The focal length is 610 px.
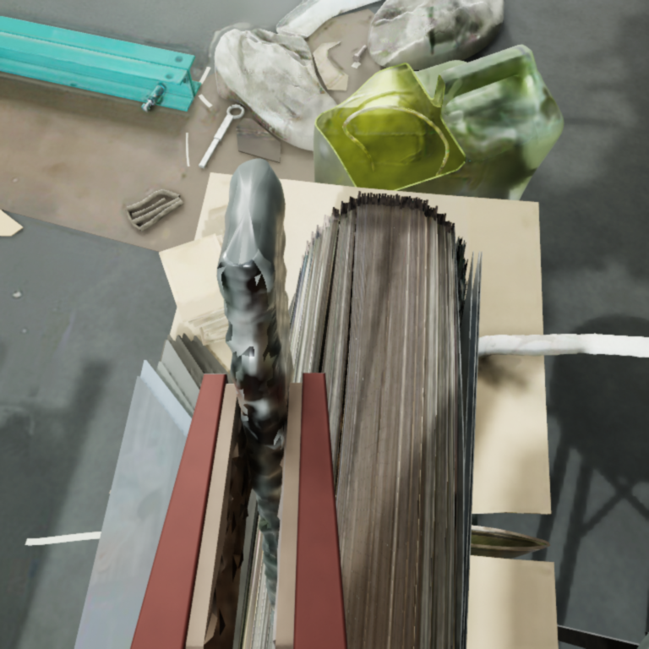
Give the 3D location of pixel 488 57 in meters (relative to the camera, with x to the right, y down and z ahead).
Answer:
(0.209, -0.341, 0.774)

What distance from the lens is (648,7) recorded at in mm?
1462

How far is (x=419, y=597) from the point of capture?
28.7 centimetres

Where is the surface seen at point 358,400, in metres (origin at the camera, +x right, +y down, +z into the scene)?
(0.018, 0.041, 0.325)

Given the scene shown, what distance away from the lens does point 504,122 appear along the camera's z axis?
0.82 m

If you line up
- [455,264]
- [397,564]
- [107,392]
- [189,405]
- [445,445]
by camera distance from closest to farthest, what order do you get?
[397,564] → [445,445] → [455,264] → [189,405] → [107,392]

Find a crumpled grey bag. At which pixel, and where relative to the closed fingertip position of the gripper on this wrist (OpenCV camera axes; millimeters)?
[292, 105], offset (-56, -469, 1150)

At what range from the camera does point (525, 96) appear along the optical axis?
32.17 inches

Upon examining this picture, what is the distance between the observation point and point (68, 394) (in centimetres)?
103.6

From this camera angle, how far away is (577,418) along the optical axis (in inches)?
40.01

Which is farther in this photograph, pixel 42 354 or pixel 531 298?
pixel 42 354

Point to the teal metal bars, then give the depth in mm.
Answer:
[82,68], 1338 mm

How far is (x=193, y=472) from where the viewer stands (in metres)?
0.08

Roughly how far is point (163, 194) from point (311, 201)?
30.95 inches

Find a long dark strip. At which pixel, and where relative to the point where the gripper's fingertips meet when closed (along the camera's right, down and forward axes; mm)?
(267, 316), offset (2, -18, -26)

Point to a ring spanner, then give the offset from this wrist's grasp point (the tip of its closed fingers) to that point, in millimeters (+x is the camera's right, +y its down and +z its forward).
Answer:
[228,120], offset (-195, -452, 1191)

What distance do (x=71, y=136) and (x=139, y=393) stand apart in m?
1.06

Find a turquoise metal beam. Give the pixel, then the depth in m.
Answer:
[105, 43], 1.298 m

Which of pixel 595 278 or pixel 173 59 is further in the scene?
pixel 173 59

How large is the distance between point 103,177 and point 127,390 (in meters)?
0.47

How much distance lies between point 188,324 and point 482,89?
60.1 cm

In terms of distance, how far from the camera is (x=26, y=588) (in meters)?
0.90
